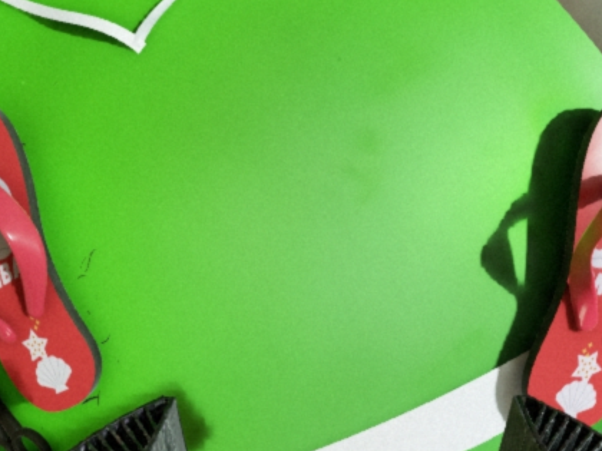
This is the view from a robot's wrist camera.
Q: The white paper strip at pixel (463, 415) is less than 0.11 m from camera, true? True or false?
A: false
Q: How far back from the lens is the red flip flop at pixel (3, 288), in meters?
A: 0.212
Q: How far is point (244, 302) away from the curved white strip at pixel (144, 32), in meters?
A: 0.150
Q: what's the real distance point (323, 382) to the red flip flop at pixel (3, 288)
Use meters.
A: 0.176
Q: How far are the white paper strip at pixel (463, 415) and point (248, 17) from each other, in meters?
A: 0.230
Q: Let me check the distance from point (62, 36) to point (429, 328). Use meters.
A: 0.256
